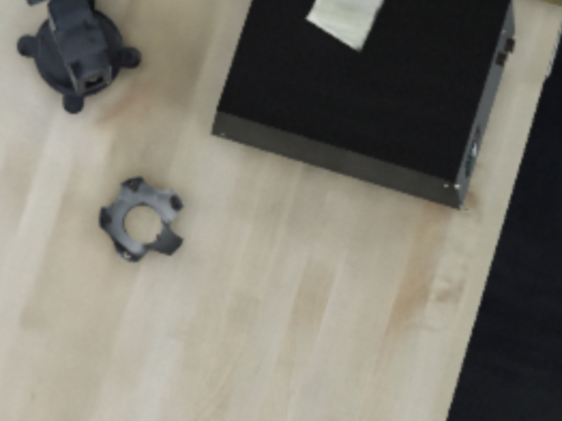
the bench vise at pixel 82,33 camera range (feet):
7
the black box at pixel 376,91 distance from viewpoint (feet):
7
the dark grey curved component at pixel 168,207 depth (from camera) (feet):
8
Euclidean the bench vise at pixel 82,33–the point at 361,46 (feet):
1
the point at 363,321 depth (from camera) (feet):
8
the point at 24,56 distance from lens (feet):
8
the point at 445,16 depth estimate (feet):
7
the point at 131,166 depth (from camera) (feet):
8
